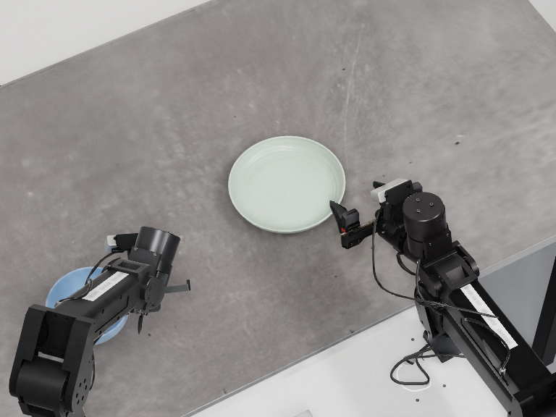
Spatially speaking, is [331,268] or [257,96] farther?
[257,96]

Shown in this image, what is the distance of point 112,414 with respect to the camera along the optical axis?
201.2cm

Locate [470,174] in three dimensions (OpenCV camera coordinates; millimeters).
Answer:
(332, -59, 2241)

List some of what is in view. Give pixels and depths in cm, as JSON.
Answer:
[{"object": "green plate", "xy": [279, 188], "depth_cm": 223.3}]

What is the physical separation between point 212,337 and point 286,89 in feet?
1.70

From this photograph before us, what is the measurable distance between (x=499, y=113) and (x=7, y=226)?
88.2cm

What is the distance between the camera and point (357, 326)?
208.3 centimetres

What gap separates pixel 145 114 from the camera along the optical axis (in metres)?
2.34

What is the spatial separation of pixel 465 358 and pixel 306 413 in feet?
1.00

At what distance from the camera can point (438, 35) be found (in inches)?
95.24

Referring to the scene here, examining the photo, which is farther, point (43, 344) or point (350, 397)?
point (350, 397)

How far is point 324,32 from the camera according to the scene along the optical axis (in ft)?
7.98

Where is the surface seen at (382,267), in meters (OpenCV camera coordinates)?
(0.172, 0.097, 2.142)

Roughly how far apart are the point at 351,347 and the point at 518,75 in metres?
0.64

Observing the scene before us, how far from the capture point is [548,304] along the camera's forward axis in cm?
265.6

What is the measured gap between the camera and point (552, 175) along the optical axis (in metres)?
2.23

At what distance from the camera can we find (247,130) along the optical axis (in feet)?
7.58
